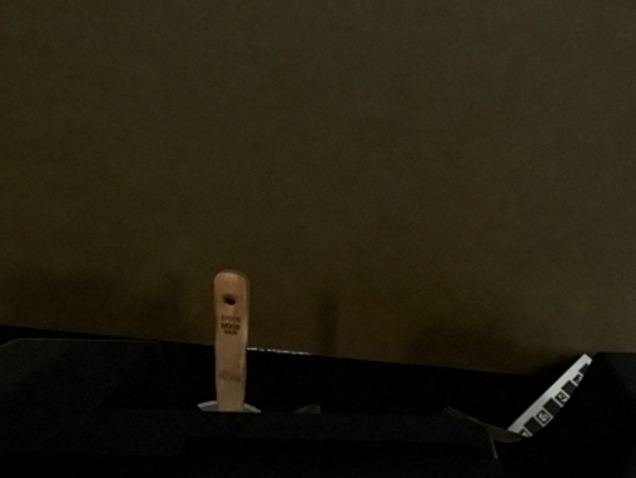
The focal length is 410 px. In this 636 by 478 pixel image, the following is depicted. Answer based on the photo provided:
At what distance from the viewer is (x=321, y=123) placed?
371 millimetres

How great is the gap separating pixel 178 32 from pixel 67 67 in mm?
97

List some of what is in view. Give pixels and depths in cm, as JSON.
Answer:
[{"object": "wooden spoon", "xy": [224, 284], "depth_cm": 28.1}]

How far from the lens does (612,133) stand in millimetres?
338

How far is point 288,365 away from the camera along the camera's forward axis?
0.567 meters

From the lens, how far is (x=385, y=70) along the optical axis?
336mm

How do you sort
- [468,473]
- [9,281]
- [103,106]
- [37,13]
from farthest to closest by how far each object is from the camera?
[9,281], [103,106], [37,13], [468,473]

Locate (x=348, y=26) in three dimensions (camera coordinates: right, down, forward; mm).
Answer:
(29, -155, 321)

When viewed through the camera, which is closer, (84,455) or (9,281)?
(84,455)

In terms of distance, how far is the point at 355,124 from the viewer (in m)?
0.367

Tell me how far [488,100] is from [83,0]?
1.011 feet

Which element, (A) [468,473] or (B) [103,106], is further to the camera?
(B) [103,106]

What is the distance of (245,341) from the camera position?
300 millimetres

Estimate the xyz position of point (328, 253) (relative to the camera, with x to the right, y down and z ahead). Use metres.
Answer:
(0.020, 0.019, 0.463)

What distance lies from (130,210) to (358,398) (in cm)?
34.8

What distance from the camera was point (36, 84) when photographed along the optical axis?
0.384 m

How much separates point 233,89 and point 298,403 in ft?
1.220

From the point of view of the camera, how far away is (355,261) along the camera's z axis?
46.7 centimetres
